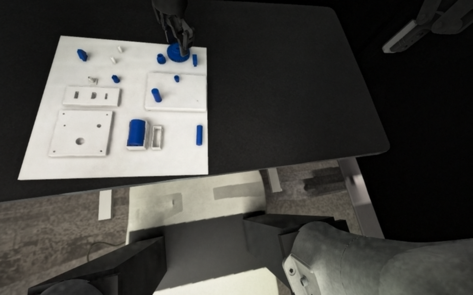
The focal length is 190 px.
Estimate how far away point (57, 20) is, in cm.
52.2
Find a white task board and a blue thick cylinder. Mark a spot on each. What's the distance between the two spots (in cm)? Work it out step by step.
White task board: pixel (74, 117), depth ≈ 43.2 cm
Blue thick cylinder: pixel (138, 139), depth ≈ 41.8 cm
Difference in the image plane ≈ 16.4 cm
Depth difference = 43.2 - 41.8 = 1.4 cm
Straight-line distance = √(difference in the image plane² + depth difference²) = √(16.4² + 1.4²) = 16.5 cm
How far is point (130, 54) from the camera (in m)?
0.52
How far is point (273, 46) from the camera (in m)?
0.62
